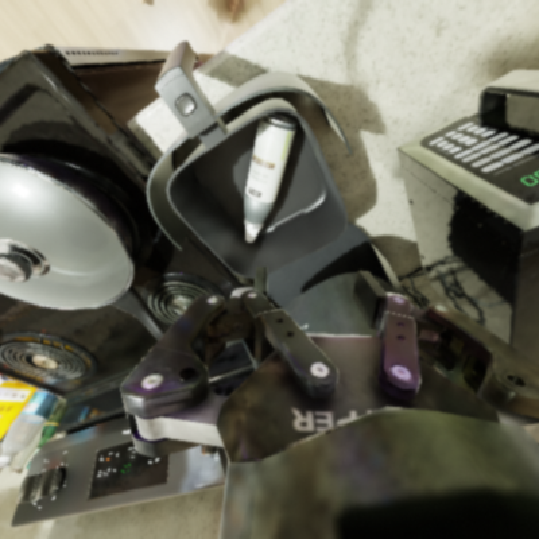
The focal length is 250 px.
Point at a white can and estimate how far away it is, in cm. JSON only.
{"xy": [282, 131], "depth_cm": 34.6}
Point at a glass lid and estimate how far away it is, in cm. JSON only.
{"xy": [15, 213], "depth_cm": 31.0}
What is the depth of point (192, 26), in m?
0.940
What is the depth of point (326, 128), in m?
0.404
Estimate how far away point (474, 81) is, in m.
0.375
